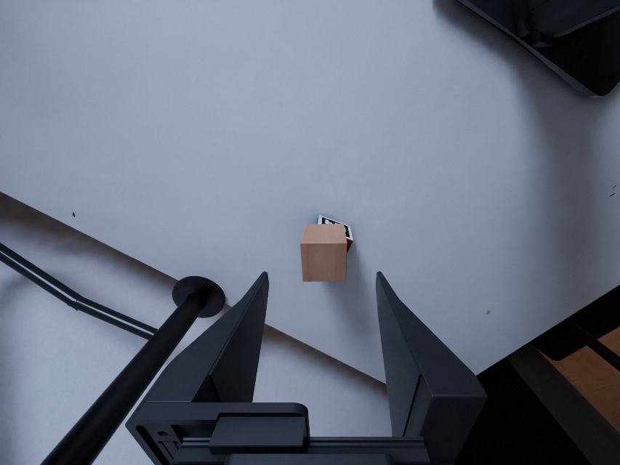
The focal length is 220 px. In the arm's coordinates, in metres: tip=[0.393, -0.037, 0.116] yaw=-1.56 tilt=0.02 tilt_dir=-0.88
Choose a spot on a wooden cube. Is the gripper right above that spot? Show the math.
Wooden cube: at (325, 265)
Spot straight below the gripper: (323, 254)
Offset right in the image ≈ 0.002 m
Offset up in the image ≈ -0.011 m
Image right, in the arm's axes = (cos(yaw), sin(yaw)) = (cos(-1.56), sin(-1.56)) = (0.011, -1.000)
Image up, in the arm's axes = (-sin(yaw), cos(yaw)) = (1.000, 0.011)
Move = offset right * image right + offset up * image up = 0.002 * (0.011, -1.000) + (-0.011) * (1.000, 0.011) = (-0.011, -0.002) m
New position = tip + move = (0.393, -0.037) + (-0.011, -0.002) = (0.382, -0.039) m
Distance to move = sqrt((-0.011)^2 + (-0.002)^2) = 0.011 m
Lined up (within 0.02 m)? 0.011 < 0.02, so yes
